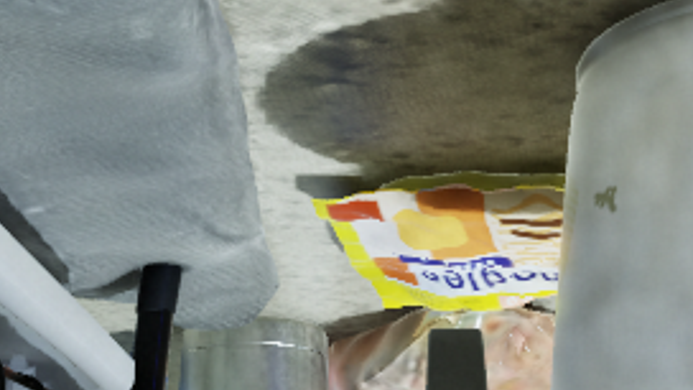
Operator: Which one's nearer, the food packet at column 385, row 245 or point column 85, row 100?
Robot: Point column 85, row 100
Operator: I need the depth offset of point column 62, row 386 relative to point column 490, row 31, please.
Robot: 140 millimetres
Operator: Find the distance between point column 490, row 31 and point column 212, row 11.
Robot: 64 millimetres
